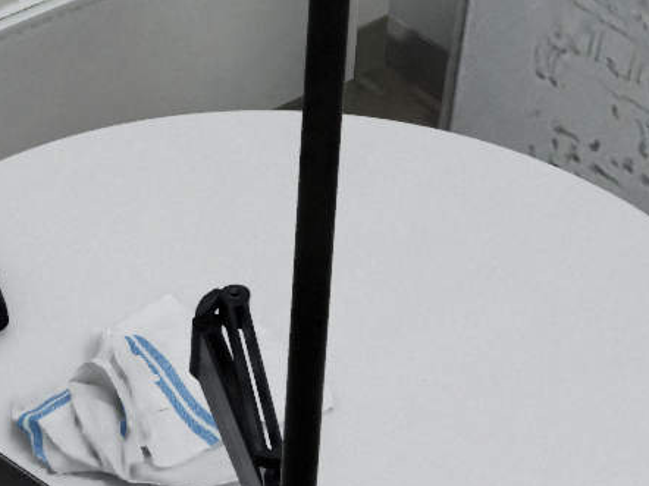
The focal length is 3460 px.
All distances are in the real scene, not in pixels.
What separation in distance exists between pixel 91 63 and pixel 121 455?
4.848 feet

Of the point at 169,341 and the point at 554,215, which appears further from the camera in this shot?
the point at 554,215

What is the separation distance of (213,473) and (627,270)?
1.667 ft

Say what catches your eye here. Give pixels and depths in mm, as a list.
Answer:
- black stand [307, 388]: 2499 mm

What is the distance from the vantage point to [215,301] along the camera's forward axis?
9.122ft

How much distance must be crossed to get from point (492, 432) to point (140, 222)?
0.428 m

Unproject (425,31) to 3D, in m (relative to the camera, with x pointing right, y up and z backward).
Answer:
(0.135, 0.284, -4.664)

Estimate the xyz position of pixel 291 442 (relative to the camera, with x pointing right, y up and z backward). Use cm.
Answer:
(-2.4, -14.6, -253.4)

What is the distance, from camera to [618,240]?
3277mm

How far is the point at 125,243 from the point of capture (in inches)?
127.22

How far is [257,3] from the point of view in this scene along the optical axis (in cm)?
452.0

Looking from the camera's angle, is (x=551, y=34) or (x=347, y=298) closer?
(x=347, y=298)

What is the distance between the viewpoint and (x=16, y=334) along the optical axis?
3.115 meters

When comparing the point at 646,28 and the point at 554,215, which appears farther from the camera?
the point at 646,28

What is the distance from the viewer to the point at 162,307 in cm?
315.2

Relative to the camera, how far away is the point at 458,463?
3.008 meters

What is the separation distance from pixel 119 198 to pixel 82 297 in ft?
0.510

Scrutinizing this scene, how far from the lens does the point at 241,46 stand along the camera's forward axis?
4.542m
